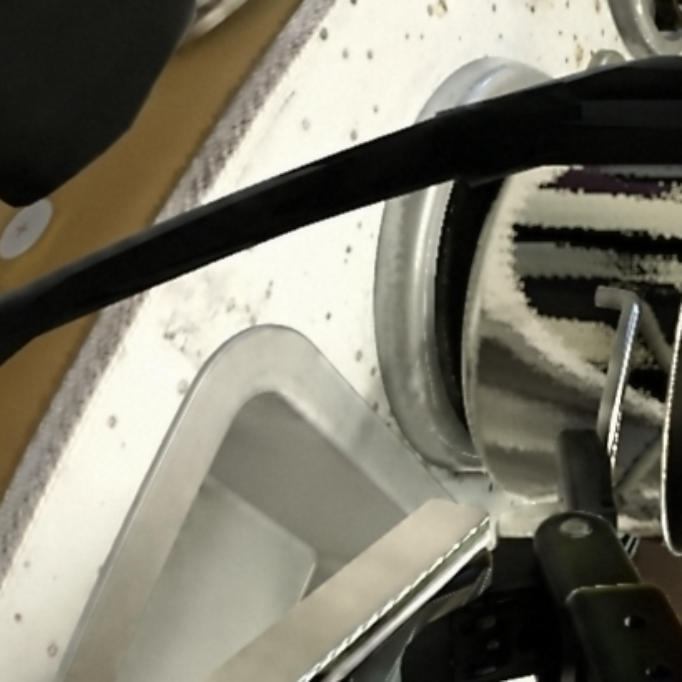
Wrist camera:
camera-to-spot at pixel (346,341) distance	0.225 m
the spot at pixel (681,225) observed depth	0.189 m
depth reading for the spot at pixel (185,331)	0.180 m
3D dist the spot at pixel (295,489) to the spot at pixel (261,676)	0.185 m
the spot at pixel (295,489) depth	0.271 m
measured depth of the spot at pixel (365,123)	0.217 m
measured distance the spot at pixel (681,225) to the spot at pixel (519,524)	0.093 m
